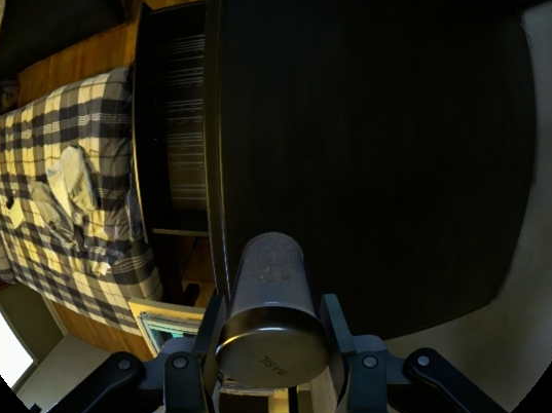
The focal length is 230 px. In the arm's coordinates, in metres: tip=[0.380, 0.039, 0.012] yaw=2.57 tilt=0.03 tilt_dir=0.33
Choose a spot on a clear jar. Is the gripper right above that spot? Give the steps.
Clear jar: pixel (269, 261)
Going straight down, the gripper lands at: (273, 259)
Error right in the image ≈ -0.001 m
Error up in the image ≈ 0.021 m
Image right, in the arm's axes = (cos(yaw), sin(yaw)) = (cos(2.57), sin(2.57)) = (-0.841, 0.541)
Image up, in the arm's axes = (-sin(yaw), cos(yaw)) = (-0.541, -0.841)
Move = error right × image right + error up × image up = -0.001 × (-0.841, 0.541) + 0.021 × (-0.541, -0.841) = (-0.011, -0.018) m
Target = tip + move = (0.380, 0.039) + (-0.011, -0.018) = (0.369, 0.021) m
Length of the move = √((-0.011)² + (-0.018)²) = 0.021 m
Lined up (within 0.02 m)? 0.021 ≥ 0.02, so no
